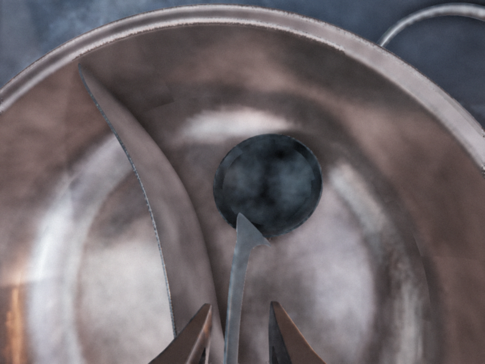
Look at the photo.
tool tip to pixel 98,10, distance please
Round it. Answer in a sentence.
The separation between the fingertips and pixel 98,10 measures 9 inches.

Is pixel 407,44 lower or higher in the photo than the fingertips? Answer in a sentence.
Pixel 407,44 is higher in the photo.

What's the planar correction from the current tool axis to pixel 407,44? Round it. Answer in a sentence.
The in-plane displacement from the gripper axis to pixel 407,44 amounts to 3 inches to the right and 4 inches up.

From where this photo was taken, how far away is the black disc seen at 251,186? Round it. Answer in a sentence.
The black disc seen at 251,186 is at a depth of 7 inches.

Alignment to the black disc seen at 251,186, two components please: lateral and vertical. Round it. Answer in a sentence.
Pointing the fingers straight at the black disc seen at 251,186 calls for a shift of 0 inches to the right and 1 inch up.

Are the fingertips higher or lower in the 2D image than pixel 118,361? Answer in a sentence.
The fingertips are higher in the 2D image.

